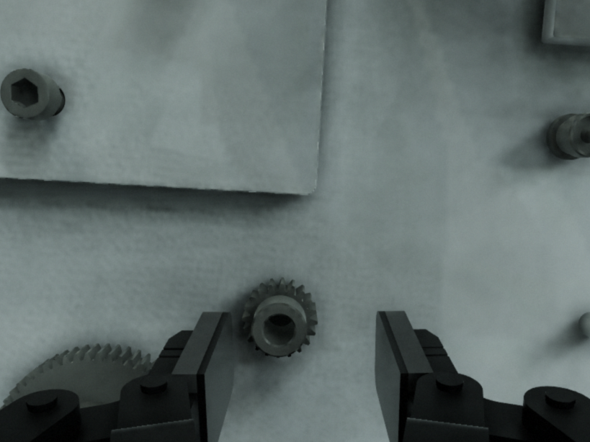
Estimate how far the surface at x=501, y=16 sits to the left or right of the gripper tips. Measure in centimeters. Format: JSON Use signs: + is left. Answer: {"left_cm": -5.9}
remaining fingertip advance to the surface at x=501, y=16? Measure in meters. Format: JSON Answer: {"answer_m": 0.049}
